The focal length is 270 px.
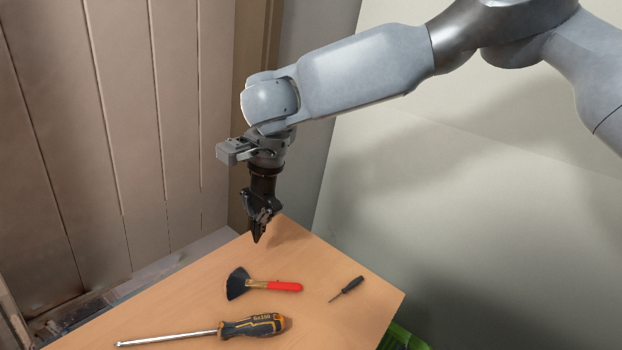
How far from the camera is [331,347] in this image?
1.537ft

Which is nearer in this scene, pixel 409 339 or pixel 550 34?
pixel 550 34

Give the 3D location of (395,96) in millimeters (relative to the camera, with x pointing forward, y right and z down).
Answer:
(380, 117, -109)

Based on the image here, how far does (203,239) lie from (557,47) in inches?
32.37

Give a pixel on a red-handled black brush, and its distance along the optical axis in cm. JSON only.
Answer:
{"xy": [232, 284], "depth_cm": 53.6}

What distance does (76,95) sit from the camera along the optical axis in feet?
1.417

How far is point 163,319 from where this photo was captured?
46.0 cm

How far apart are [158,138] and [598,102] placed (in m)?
0.661

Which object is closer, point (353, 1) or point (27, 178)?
point (27, 178)

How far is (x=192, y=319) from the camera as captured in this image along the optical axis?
46.9 centimetres

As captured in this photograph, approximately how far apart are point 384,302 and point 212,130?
54.7cm

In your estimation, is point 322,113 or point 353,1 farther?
point 353,1

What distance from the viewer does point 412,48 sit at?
35.2 cm

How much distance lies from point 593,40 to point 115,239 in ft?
2.677

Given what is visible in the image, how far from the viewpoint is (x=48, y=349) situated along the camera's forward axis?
0.395 meters

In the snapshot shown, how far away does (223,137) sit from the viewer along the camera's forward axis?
2.297ft

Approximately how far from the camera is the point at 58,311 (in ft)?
1.794

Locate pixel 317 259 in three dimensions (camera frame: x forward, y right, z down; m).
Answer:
(0.641, 0.015, 0.198)
